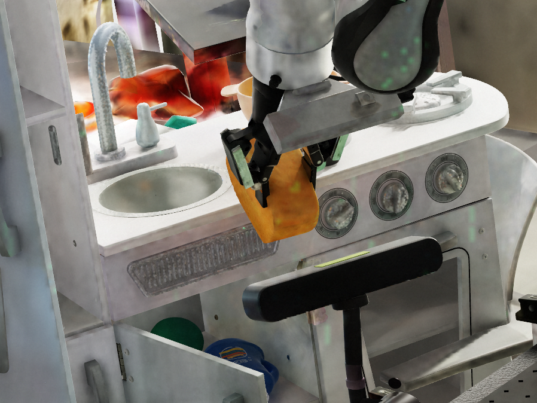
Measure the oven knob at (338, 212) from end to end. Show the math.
Physical size ≈ 3.4 cm
Edge pixels: (331, 227), (345, 200)
Apparent size = √((345 − 331)² + (227 − 200)²) = 30 px
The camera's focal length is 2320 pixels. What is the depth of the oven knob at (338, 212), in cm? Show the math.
Distance = focal length × physical size / apparent size = 2320 × 3.4 / 30 = 262.9 cm
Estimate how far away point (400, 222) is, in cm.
265.2
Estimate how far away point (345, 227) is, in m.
2.618
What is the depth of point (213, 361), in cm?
238.1
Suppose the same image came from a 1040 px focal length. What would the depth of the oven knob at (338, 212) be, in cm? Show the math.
Distance = focal length × physical size / apparent size = 1040 × 3.4 / 30 = 117.9 cm
